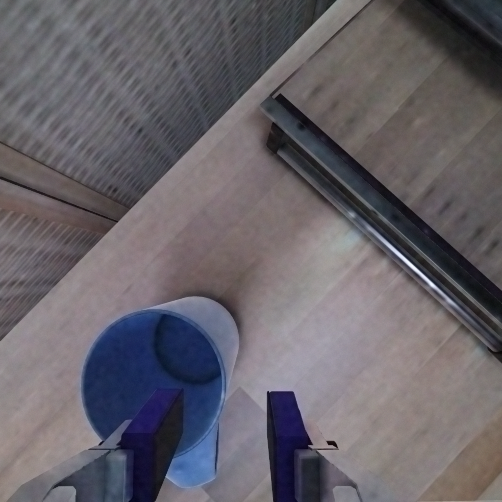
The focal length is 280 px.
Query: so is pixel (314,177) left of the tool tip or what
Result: no
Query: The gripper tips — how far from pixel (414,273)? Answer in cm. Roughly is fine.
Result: approx. 19 centimeters
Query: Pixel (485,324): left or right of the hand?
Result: right
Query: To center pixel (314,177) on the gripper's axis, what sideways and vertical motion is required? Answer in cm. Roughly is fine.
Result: 6 centimeters right / 14 centimeters up
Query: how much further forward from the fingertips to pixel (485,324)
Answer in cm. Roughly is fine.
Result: approx. 10 centimeters
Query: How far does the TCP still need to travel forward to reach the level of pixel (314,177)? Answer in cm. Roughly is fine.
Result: approx. 11 centimeters
